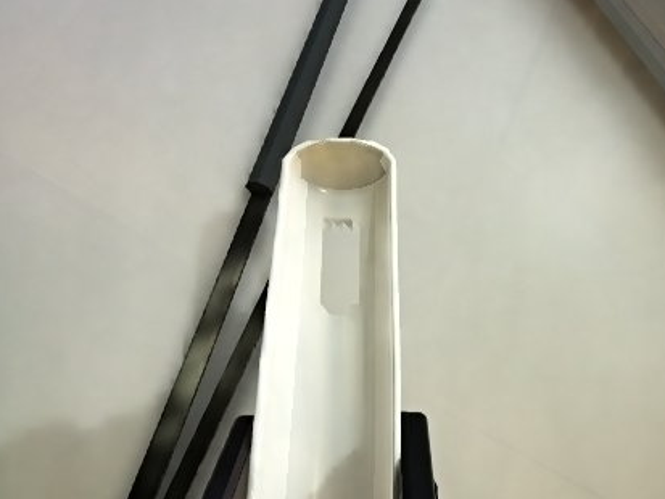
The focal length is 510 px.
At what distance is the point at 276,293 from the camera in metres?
0.12

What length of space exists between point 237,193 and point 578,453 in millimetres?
191

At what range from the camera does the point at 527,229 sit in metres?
0.24

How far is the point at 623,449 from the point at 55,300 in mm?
248

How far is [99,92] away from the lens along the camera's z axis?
29.7 centimetres

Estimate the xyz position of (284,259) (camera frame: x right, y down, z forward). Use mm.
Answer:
(-11, 3, 122)

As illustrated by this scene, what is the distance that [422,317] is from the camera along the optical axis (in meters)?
0.22

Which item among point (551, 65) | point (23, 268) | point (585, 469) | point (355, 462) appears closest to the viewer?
point (355, 462)

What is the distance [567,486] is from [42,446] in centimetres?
20.4

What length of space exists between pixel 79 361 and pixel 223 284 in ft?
0.22

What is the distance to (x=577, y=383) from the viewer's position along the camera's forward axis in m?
0.20

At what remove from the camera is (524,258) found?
0.752ft

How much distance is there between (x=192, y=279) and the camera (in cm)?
23.8

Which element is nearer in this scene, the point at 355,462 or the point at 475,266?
the point at 355,462

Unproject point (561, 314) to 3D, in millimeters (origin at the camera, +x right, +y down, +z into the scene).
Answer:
(101, 29, 215)

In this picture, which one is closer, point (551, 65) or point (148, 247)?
point (148, 247)

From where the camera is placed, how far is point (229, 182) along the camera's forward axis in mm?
262
